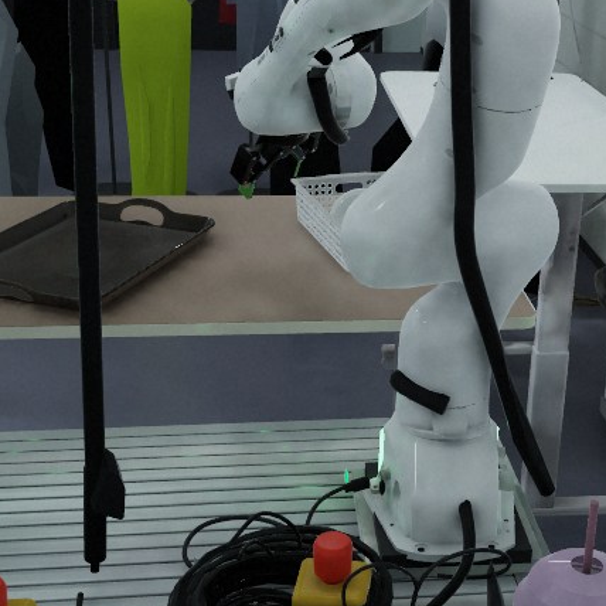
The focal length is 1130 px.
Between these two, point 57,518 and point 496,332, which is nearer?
point 496,332

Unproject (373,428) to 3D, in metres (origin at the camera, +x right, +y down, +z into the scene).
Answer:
(0.099, 0.176, 1.592)

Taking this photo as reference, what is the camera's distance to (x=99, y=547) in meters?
1.23

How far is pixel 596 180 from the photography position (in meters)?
2.23

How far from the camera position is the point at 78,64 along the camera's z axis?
1038mm

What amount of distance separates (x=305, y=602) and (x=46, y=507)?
1.411 ft

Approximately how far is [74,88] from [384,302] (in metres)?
0.70

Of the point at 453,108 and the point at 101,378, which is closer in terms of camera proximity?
the point at 453,108

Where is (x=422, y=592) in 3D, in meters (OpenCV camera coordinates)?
(0.132, 0.319, 1.243)

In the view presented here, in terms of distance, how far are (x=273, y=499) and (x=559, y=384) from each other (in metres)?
1.25

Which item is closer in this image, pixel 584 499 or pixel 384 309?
pixel 384 309

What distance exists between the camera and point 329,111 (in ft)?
4.58

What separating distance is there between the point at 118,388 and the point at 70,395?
138mm

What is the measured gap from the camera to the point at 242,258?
5.931 feet

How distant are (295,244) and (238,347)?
1.81m

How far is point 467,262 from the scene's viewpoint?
1.16 meters

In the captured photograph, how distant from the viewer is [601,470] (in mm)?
2935

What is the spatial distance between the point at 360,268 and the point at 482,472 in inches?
10.87

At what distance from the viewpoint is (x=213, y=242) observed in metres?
1.88

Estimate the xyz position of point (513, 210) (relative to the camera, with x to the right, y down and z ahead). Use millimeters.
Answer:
(231, -102, 1232)

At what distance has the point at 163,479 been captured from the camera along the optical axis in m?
1.47

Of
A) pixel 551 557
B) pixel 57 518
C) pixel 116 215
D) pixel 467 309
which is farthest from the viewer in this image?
pixel 116 215

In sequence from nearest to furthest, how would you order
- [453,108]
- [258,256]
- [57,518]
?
[453,108] < [57,518] < [258,256]
